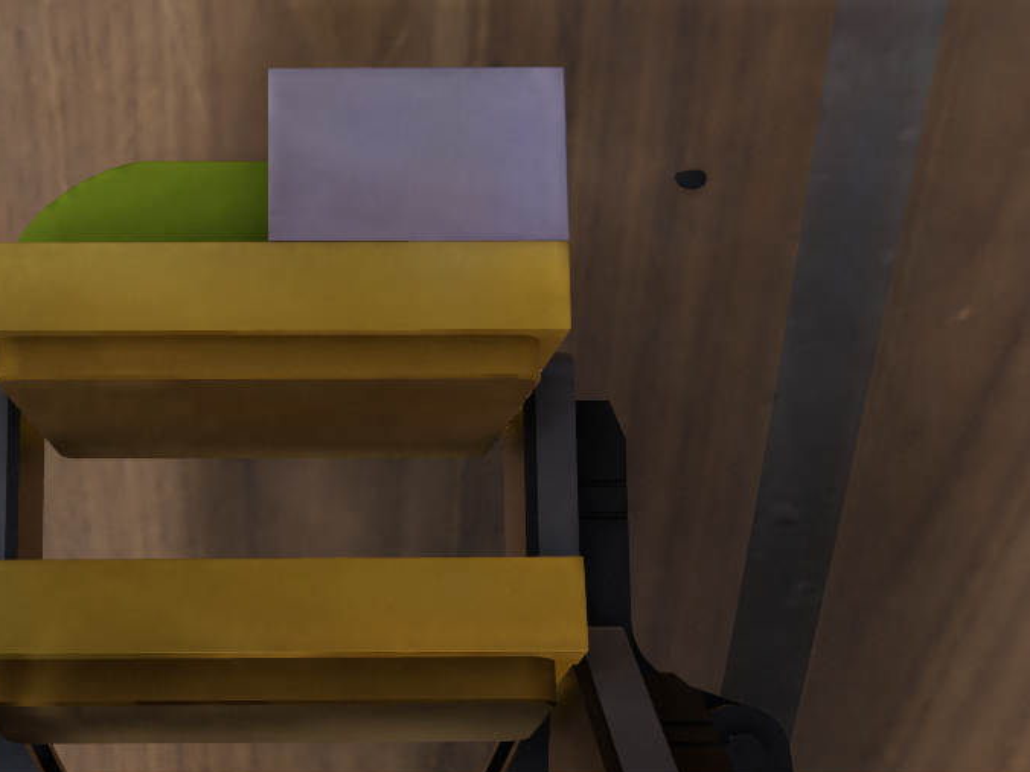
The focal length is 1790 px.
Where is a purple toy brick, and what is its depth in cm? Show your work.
Position in the image: (351, 165)
Endpoints: (268, 154), (566, 154)
Size in pixels = 566 - 268 = 298 px
True size: about 3.2 cm
Depth = focal length * true size / size in pixels = 1790 * 3.2 / 298 = 19.2 cm
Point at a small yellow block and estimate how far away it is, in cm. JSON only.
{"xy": [86, 632], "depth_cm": 17.6}
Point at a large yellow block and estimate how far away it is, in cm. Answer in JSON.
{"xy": [401, 382], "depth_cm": 19.2}
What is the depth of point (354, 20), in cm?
32.6
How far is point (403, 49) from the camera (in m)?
0.330
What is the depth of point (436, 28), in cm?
32.7
